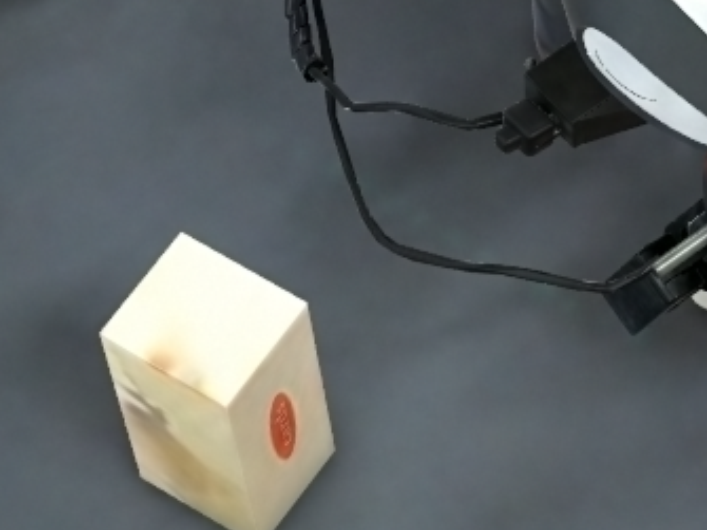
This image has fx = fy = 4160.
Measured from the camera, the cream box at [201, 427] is 5.9 feet away.
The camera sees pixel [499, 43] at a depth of 6.6 feet.
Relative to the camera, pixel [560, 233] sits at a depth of 6.4 feet.
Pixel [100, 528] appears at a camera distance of 6.2 feet.
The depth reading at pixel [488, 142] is 6.5 feet.
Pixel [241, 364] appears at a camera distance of 5.8 feet.
